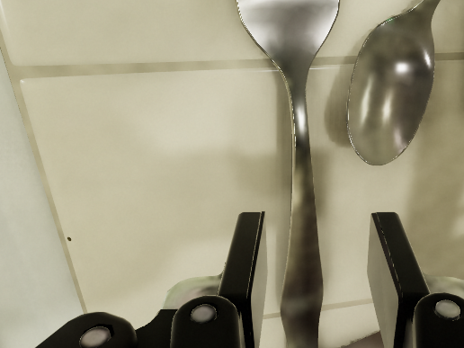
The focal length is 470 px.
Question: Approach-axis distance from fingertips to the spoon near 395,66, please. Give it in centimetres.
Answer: 4.4 cm

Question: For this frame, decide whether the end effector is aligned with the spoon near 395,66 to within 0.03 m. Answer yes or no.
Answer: No

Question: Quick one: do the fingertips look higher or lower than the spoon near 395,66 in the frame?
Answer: Lower

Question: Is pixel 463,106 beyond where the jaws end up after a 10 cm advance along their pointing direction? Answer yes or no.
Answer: No

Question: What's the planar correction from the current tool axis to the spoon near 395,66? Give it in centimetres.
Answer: Right: 2.6 cm / up: 3.9 cm

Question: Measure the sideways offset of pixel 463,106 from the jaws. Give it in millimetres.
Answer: Right: 54 mm

